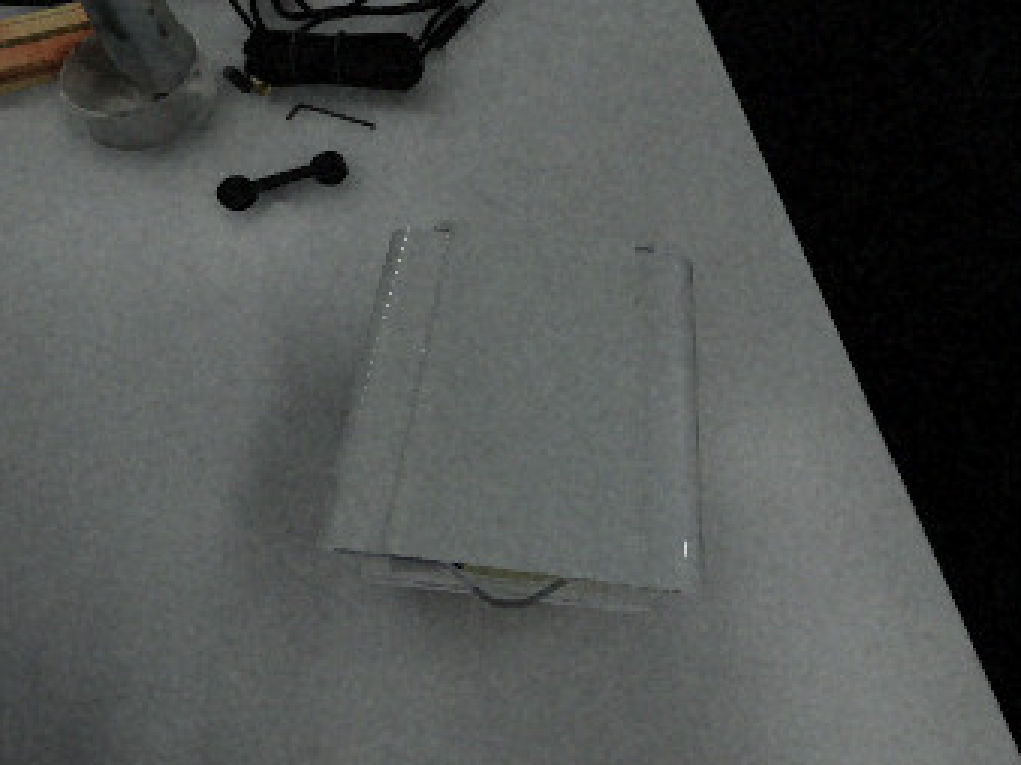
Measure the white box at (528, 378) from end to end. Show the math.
Actual span ≈ 12.7 cm
Edge pixels: (506, 607), (543, 232)
Span in pixels = √((543 − 506)² + (607 − 232)²) = 377 px
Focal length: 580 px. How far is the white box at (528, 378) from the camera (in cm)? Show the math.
Distance = focal length × actual span ÷ span in pixels = 580 × 12.7 ÷ 377 = 19.5 cm
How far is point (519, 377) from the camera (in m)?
0.19
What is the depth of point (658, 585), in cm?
16.5
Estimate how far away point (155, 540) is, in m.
0.30
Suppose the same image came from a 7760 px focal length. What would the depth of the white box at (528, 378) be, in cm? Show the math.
Distance = focal length × actual span ÷ span in pixels = 7760 × 12.7 ÷ 377 = 261.4 cm
